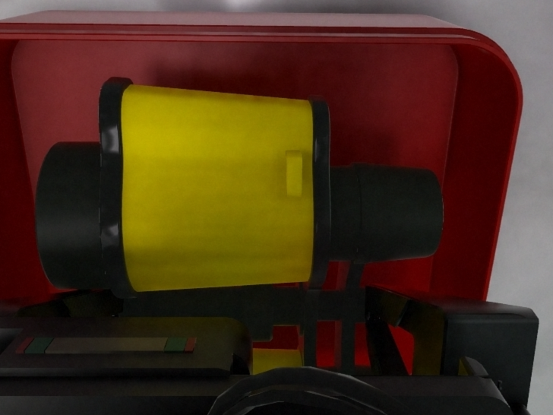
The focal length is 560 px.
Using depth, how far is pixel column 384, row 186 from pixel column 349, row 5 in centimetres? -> 8.4
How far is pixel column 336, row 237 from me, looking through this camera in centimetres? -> 16.4
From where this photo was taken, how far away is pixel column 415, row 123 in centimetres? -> 22.6
